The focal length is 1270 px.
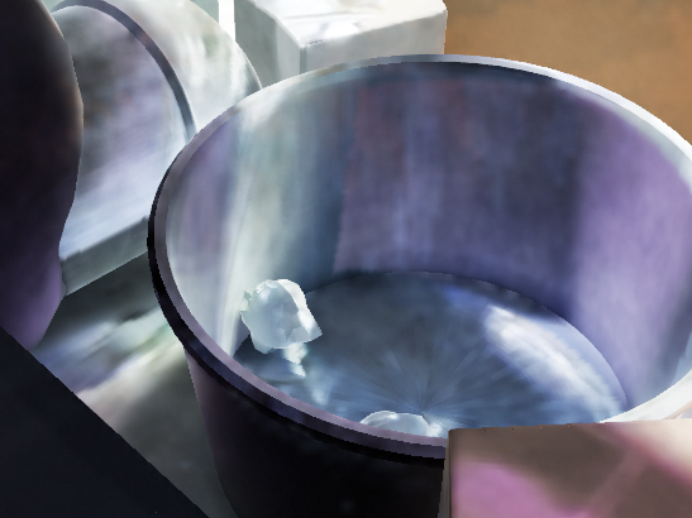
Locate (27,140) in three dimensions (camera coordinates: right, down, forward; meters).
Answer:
(-0.146, -0.054, 0.577)

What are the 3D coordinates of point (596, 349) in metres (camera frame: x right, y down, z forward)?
(0.136, 0.049, 0.694)

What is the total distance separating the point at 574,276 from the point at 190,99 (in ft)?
0.75

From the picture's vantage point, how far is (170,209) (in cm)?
57.6

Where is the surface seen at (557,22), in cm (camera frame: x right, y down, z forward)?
(12.8, -14.4, 77.3)

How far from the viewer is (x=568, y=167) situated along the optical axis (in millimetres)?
673

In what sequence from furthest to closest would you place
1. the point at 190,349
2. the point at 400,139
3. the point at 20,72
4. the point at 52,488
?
the point at 400,139, the point at 20,72, the point at 190,349, the point at 52,488

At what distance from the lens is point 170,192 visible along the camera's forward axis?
582mm

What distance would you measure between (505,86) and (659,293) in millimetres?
134

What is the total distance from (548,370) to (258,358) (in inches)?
6.12

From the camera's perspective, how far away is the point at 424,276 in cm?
73.5

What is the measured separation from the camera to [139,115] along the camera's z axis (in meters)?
0.64

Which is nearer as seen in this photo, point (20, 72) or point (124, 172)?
point (20, 72)

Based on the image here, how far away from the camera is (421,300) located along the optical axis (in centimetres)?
72.0

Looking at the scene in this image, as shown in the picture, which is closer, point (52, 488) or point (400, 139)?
point (52, 488)

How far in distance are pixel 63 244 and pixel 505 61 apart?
0.809 ft

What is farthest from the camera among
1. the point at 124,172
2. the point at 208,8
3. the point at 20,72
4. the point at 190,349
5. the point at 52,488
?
the point at 208,8

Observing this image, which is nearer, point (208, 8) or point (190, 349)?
point (190, 349)

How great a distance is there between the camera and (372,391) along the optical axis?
66.8cm

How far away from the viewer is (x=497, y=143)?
0.69 m

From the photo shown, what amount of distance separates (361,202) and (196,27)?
0.431 feet

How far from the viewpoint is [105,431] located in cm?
30.3

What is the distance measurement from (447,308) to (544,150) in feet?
0.35
